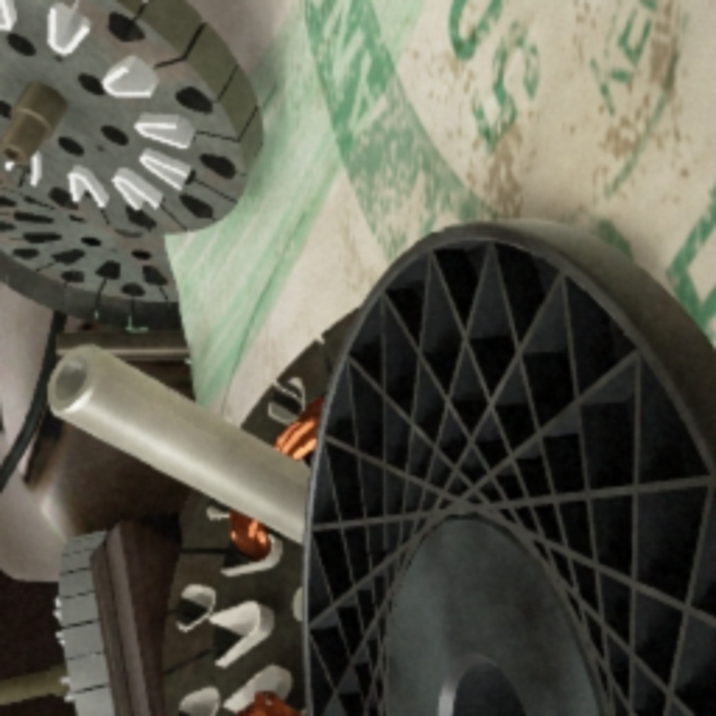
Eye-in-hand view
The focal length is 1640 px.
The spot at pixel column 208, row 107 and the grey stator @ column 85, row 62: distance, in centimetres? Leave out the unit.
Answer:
3.6
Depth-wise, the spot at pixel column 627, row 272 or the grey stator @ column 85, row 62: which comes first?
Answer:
spot at pixel column 627, row 272
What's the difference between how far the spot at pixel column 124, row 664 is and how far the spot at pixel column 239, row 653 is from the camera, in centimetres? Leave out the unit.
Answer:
33.5
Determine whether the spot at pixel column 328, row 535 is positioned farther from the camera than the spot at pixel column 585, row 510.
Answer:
Yes.
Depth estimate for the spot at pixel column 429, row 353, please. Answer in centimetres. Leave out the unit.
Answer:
19.0
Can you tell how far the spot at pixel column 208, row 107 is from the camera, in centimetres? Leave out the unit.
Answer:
46.7
